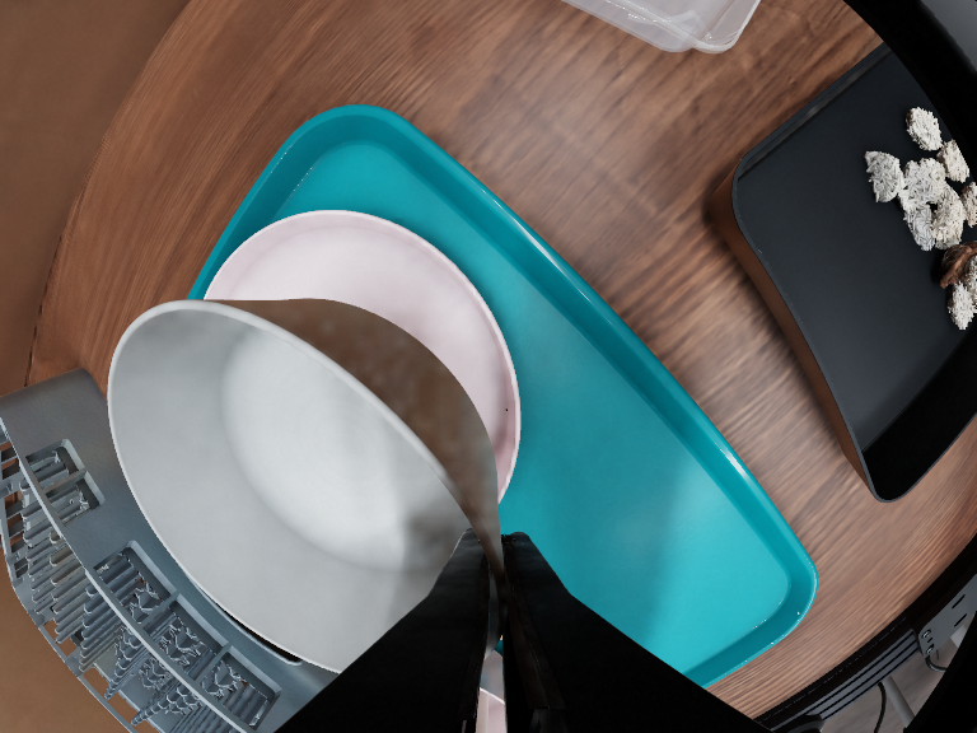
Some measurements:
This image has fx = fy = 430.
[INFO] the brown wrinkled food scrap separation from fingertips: 27.0 centimetres
